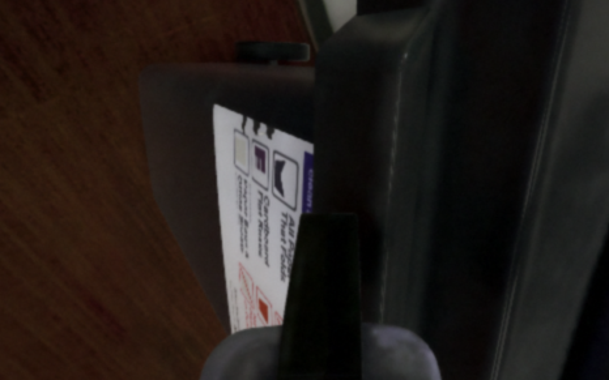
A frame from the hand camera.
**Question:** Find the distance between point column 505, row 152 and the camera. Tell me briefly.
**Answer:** Depth: 65 mm.

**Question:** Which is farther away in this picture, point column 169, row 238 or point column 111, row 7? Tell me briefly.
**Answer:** Point column 169, row 238 is further.

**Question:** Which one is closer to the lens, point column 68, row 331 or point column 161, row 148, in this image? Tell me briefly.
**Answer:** Point column 161, row 148 is nearer.

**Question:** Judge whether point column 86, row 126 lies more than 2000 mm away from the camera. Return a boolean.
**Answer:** false

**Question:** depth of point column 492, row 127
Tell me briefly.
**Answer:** Depth: 66 mm.

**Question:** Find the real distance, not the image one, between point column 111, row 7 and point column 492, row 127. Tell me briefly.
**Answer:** Best guess: 991 mm.

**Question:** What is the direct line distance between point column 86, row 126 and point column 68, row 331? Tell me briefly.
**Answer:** Best guess: 525 mm.

